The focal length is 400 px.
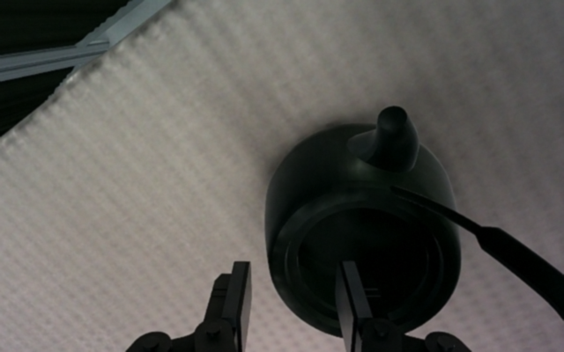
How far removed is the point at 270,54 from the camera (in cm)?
19.9

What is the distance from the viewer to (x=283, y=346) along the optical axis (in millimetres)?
270

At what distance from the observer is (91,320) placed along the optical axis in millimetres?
284

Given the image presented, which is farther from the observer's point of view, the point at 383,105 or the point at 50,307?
the point at 50,307

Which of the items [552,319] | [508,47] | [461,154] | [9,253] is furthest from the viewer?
[9,253]

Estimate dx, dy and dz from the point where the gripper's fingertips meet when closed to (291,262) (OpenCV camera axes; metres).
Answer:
(-0.001, -0.009, 0.006)

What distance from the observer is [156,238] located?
9.83 inches

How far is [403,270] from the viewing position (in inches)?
8.91

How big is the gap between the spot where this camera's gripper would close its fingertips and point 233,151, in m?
0.09

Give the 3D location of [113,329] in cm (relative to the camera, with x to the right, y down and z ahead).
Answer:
(-11.9, 10.8, 28.4)

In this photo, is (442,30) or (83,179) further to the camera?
(83,179)

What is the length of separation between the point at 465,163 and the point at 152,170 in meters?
0.17

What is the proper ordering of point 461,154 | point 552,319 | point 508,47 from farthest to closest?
point 552,319, point 461,154, point 508,47

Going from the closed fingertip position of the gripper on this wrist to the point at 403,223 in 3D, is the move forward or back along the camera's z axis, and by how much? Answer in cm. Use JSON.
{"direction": "forward", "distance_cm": 5.0}

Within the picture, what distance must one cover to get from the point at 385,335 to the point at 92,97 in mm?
189

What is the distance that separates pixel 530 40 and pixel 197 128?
16.6 centimetres

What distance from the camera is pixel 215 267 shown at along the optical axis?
0.829 ft

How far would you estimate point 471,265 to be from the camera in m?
0.23

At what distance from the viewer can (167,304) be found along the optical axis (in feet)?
0.88

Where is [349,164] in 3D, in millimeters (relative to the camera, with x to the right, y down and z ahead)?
(28, -5, 166)

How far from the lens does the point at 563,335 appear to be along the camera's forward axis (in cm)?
23.9

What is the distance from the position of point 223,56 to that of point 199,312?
166mm

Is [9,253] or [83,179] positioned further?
[9,253]

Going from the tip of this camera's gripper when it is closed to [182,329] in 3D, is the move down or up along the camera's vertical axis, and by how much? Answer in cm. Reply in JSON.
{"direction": "down", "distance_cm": 5.8}

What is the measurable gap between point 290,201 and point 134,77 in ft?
0.37

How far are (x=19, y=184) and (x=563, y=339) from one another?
340mm

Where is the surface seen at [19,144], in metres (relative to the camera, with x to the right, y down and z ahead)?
(-0.154, -0.018, 0.237)
